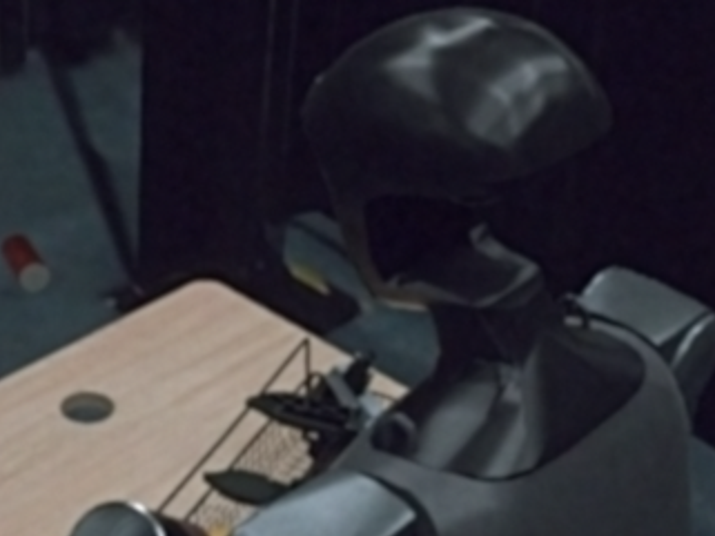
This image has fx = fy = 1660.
Question: How far is it from the spot at column 27, row 270 over to the spot at column 642, row 477?
A) 96.7 centimetres
B) 209.2 centimetres
Answer: B) 209.2 centimetres

Question: What's the range from the camera to the spot at column 272, row 417?
A) 53.1 centimetres
B) 116.3 centimetres
C) 11.0 centimetres
D) 24.2 centimetres
Answer: B) 116.3 centimetres

Question: Work out how far the spot at column 101, row 530 is from the spot at column 353, row 214.
A) 43.0 centimetres
B) 121.7 centimetres
C) 72.3 centimetres
Answer: A) 43.0 centimetres

Question: In terms of depth, which comes first from the camera: the spot at column 642, row 477 or the spot at column 266, row 354?
A) the spot at column 266, row 354
B) the spot at column 642, row 477
Answer: B) the spot at column 642, row 477

Question: Of the spot at column 353, row 214 and the spot at column 27, row 270, which lies nearer to the camera?
A) the spot at column 27, row 270
B) the spot at column 353, row 214
Answer: B) the spot at column 353, row 214

